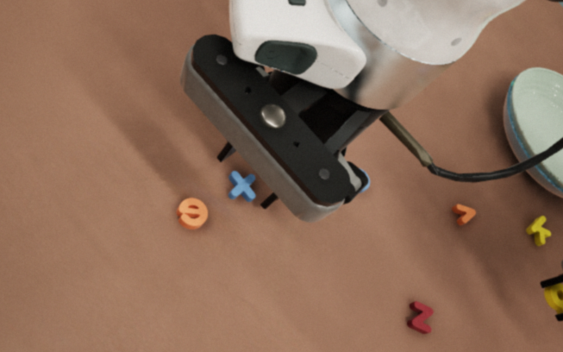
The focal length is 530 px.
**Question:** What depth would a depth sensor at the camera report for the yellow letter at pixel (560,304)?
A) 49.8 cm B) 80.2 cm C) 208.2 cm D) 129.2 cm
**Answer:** A

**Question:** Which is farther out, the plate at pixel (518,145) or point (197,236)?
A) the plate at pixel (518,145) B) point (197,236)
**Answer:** A

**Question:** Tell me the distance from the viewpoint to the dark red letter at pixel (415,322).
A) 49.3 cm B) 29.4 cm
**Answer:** A

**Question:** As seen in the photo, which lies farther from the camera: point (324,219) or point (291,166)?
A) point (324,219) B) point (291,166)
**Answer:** A

